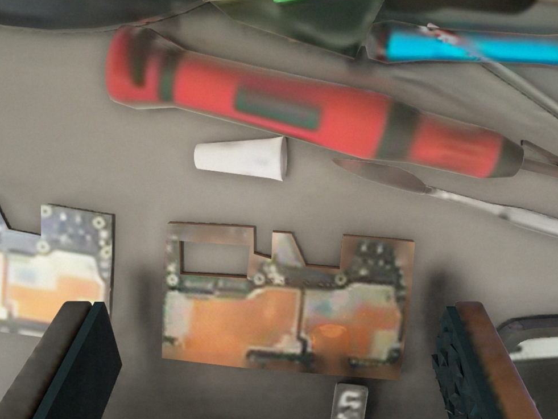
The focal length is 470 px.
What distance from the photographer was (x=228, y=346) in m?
0.132

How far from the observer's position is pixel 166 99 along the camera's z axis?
0.359ft

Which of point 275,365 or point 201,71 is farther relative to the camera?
point 275,365

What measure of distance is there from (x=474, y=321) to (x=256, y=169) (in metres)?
0.060

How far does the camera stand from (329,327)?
0.423 ft

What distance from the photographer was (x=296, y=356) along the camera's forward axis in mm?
131

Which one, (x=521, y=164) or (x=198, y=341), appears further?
(x=198, y=341)

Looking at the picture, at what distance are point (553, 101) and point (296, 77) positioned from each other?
64mm

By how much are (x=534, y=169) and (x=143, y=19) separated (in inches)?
4.01

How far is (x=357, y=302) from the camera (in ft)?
0.417

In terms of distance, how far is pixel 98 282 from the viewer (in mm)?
130

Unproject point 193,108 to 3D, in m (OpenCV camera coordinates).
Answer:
(-0.020, -0.024, 0.111)

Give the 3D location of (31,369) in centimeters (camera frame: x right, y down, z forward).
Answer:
(-4.5, 2.9, 8.8)

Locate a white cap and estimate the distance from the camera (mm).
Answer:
(262,160), 115 mm

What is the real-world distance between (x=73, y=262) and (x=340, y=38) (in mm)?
91

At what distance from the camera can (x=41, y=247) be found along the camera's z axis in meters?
0.129

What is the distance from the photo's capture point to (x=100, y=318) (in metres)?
0.100
